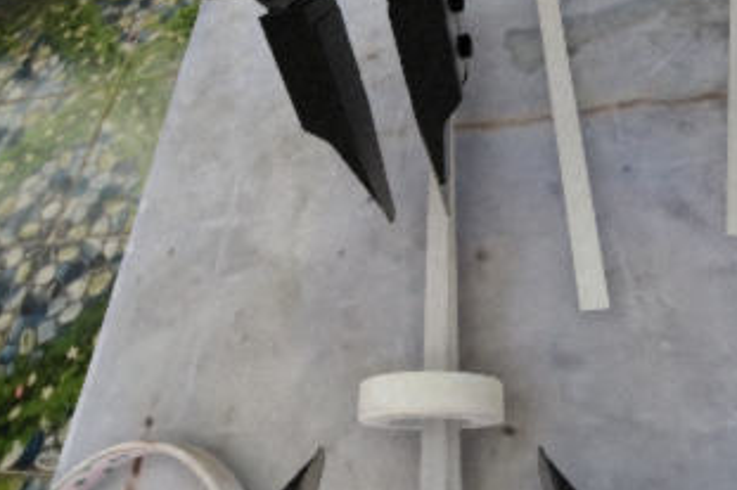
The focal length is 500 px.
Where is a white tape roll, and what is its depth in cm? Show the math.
Pixel: (479, 396)
Opposite edges: (360, 400), (501, 400)
Apparent span = 501 - 360 = 141 px
Physical span ≈ 3.7 cm
Depth = focal length · physical span / apparent span = 500 · 3.7 / 141 = 13.1 cm
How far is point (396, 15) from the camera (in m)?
0.102
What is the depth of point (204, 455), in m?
0.167
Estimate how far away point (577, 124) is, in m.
0.191
